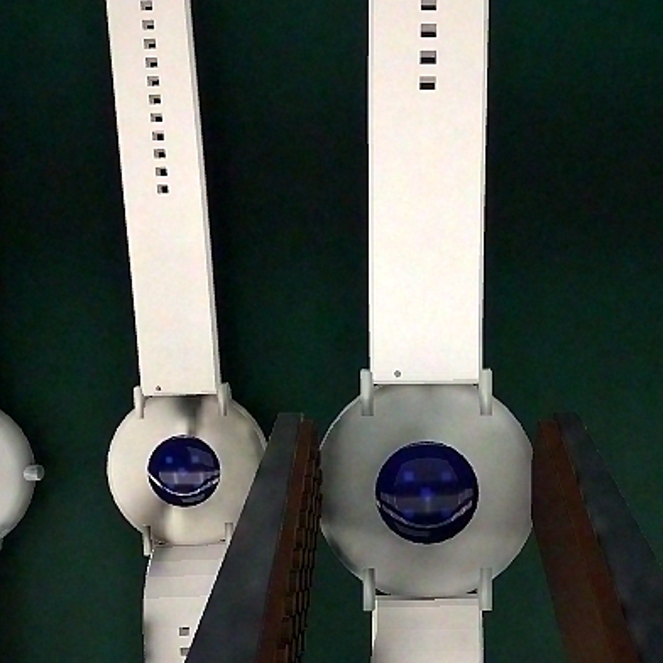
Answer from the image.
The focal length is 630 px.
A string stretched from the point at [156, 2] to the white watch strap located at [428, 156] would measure 95 millimetres.
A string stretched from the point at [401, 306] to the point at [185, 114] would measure 89 millimetres.
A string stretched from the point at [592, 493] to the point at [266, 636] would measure 54 millimetres.
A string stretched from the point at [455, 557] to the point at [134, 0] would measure 155 millimetres.
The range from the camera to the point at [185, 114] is 173 millimetres.
